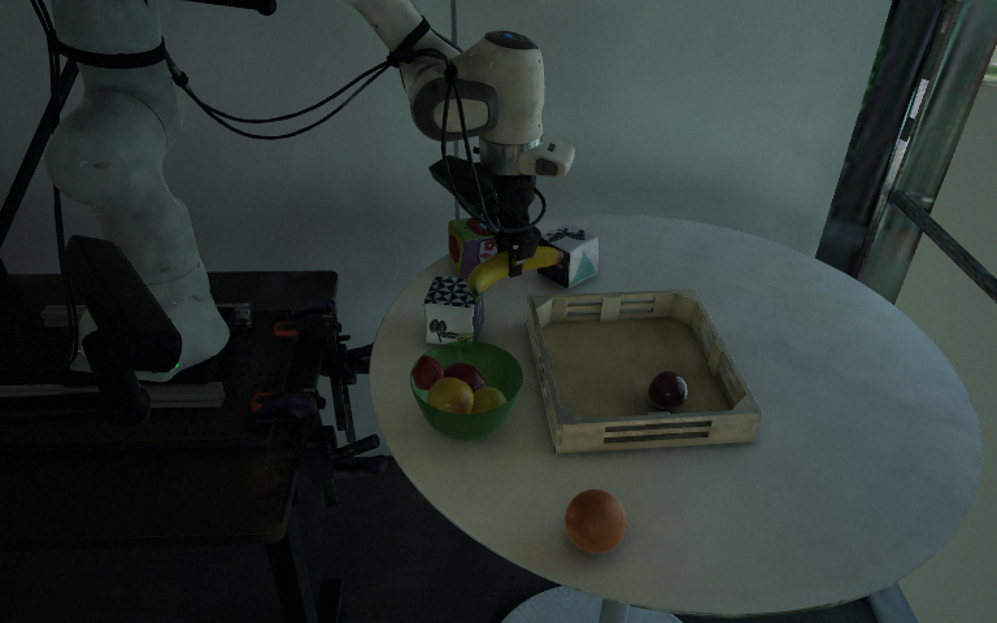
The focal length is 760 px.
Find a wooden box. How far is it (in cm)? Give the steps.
Pixel: (618, 351)
Opposite edges: (537, 374), (734, 362)
Apparent span = √((734 - 537)² + (374 - 362)²) = 197 px
Real span ≈ 28.8 cm
Distance = focal length · real span / apparent span = 760 · 28.8 / 197 = 111.1 cm
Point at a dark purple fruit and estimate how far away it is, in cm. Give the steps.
Pixel: (665, 390)
Opposite edges: (648, 390), (686, 390)
Apparent span = 686 - 648 = 38 px
Real span ≈ 5.4 cm
Distance = focal length · real span / apparent span = 760 · 5.4 / 38 = 108.0 cm
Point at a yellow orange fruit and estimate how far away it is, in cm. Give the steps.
Pixel: (448, 395)
Opposite edges: (427, 395), (473, 395)
Apparent span = 473 - 427 = 46 px
Real span ≈ 6.0 cm
Distance = focal length · real span / apparent span = 760 · 6.0 / 46 = 99.1 cm
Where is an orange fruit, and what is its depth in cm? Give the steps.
Pixel: (583, 523)
Opposite edges: (595, 489), (595, 552)
Apparent span = 552 - 489 = 63 px
Real span ≈ 7.0 cm
Distance = focal length · real span / apparent span = 760 · 7.0 / 63 = 84.4 cm
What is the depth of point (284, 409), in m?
1.050
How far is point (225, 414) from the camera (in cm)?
108.6
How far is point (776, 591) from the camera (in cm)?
86.5
